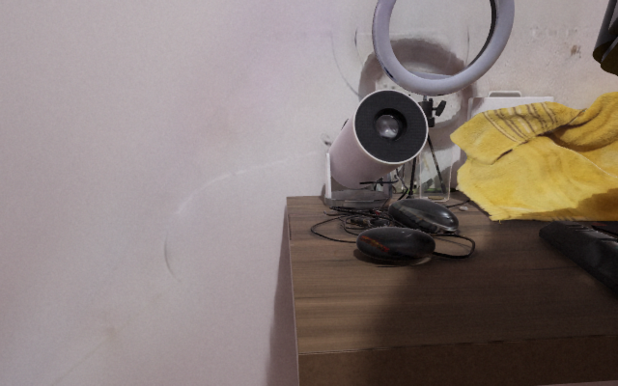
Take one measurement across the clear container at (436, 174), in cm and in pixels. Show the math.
Actual size ≈ 9.2 cm
Opposite edges: (436, 145), (436, 201)
Size in the image = 201 - 145 = 56 px
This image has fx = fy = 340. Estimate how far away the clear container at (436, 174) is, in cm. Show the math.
Distance from the camera = focal length · actual size / size in the image = 340 · 9.2 / 56 = 55.9 cm
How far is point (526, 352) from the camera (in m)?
0.193
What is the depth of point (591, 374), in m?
0.198
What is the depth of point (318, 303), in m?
0.237
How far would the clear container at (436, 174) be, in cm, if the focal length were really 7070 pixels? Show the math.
Distance from the camera = focal length · actual size / size in the image = 7070 · 9.2 / 56 = 1161.5 cm
